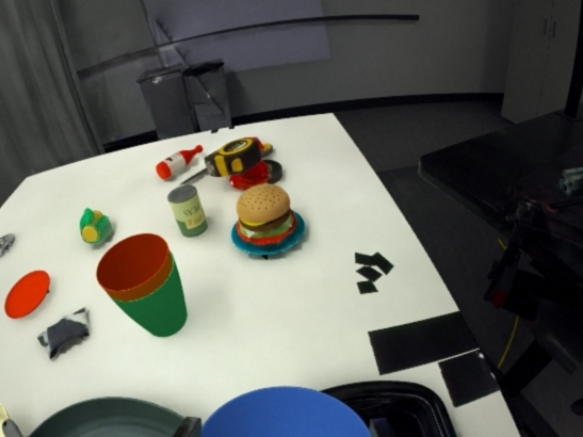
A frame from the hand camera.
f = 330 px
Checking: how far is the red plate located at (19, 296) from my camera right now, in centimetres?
36.8 centimeters
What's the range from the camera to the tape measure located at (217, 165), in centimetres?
51.1 centimeters
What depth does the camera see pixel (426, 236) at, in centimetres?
150.2 centimeters
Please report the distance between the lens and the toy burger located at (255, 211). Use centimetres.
38.1 centimeters
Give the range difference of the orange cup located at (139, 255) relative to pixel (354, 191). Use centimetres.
-18.2 centimeters
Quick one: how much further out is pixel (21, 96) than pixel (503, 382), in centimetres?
37.4 centimeters
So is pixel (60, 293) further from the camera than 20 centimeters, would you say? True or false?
true
